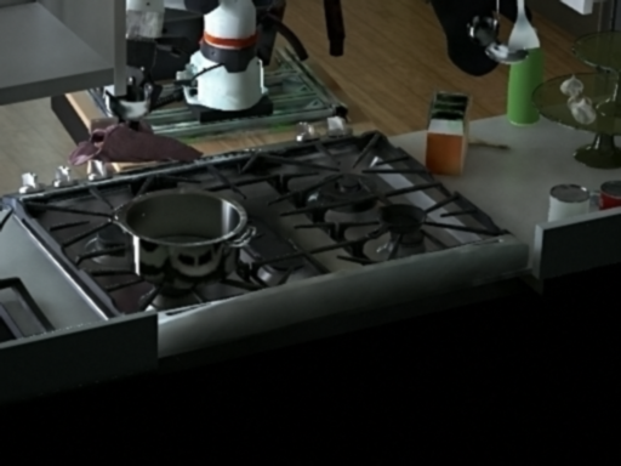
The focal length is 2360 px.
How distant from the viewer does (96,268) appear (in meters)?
4.322

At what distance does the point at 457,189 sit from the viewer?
460.1 cm

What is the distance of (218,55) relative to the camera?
510.8 cm

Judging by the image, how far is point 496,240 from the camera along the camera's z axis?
168.99 inches

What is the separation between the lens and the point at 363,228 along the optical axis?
4503 millimetres

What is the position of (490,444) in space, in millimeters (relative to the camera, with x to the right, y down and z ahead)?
(338, 397, 4433)

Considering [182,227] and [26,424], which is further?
[182,227]

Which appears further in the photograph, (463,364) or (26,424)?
(463,364)

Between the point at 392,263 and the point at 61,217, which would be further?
the point at 61,217

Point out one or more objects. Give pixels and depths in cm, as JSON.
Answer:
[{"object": "small black pan", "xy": [403, 217], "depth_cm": 437.8}, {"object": "steel pot", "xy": [187, 243], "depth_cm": 424.6}, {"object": "dusty purple towel", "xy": [153, 147], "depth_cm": 434.4}, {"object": "hanging utensil", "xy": [528, 38], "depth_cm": 417.8}]

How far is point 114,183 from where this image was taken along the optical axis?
4.476 m

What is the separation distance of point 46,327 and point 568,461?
1103 millimetres

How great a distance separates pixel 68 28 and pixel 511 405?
1.170 metres

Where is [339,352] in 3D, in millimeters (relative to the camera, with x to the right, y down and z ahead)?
(50, 210, 4164)

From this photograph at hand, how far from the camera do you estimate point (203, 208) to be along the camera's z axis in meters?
4.248

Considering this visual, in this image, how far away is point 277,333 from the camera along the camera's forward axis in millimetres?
4143

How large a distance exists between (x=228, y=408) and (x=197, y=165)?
2.135ft

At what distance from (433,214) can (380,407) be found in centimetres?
45.7
